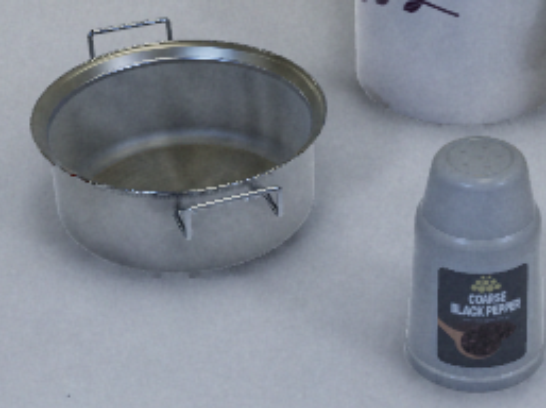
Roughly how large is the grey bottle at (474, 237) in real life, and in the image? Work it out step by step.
True span ≈ 7.8 cm
Edges: (474, 136), (474, 393)
Span in pixels = 393 - 136 = 257 px
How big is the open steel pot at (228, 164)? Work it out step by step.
True span ≈ 10.1 cm
Edges: (34, 106), (314, 197)
Span in pixels = √((314 - 34)² + (197 - 106)²) = 294 px
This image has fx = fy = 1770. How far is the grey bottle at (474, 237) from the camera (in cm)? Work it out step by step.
Distance from the camera = focal length · true span / span in pixels = 1770 · 7.8 / 257 = 53.7 cm
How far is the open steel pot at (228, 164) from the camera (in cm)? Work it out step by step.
Distance from the camera = focal length · true span / span in pixels = 1770 · 10.1 / 294 = 60.8 cm
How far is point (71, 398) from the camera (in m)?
0.542
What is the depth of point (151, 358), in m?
0.557
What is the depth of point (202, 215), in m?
0.575
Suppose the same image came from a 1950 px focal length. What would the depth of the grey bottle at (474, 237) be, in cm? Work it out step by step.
Distance from the camera = focal length · true span / span in pixels = 1950 · 7.8 / 257 = 59.2 cm
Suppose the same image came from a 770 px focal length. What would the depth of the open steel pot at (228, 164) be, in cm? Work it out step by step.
Distance from the camera = focal length · true span / span in pixels = 770 · 10.1 / 294 = 26.5 cm
